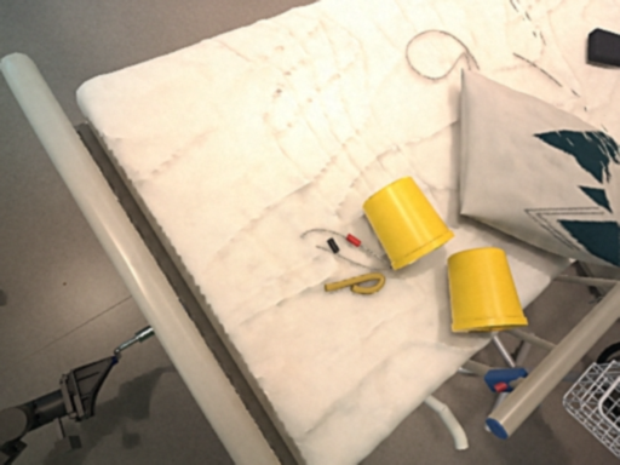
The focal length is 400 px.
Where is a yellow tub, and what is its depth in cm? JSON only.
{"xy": [391, 213], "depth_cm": 71.5}
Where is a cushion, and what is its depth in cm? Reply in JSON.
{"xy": [547, 160], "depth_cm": 78.3}
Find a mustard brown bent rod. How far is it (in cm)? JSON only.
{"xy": [366, 291], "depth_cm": 75.5}
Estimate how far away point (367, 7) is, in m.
0.956
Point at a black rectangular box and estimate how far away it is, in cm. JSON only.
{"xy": [603, 50], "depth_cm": 108.3}
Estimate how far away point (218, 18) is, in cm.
156.5
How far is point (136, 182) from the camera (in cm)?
70.4
